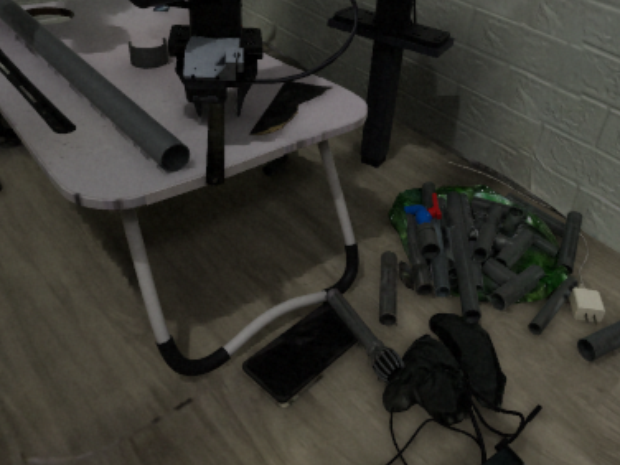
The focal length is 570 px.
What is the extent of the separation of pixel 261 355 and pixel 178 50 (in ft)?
1.245

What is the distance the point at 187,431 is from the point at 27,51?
557 millimetres

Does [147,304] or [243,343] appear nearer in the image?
[147,304]

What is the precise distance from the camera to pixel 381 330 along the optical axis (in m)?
0.792

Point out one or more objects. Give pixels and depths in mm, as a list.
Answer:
- black crumpled fabric (431,368): 712 mm
- grey pipe (385,314): 784 mm

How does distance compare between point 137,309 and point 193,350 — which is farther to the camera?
point 137,309

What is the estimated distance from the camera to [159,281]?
0.853 metres

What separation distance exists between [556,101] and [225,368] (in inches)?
26.86

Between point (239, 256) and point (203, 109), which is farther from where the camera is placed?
point (239, 256)

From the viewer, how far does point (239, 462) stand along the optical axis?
64.7cm

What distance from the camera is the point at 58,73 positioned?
2.561 ft

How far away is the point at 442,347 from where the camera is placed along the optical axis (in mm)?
736

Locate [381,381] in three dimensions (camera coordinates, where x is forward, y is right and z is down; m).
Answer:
(0.728, 0.093, 0.186)

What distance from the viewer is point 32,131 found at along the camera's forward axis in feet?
2.178

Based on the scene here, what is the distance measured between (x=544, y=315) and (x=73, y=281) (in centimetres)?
66.5

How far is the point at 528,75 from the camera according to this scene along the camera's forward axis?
0.949 meters

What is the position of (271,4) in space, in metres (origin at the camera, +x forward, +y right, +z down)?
(1.472, -0.099, -0.600)

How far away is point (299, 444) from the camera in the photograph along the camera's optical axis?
2.175ft
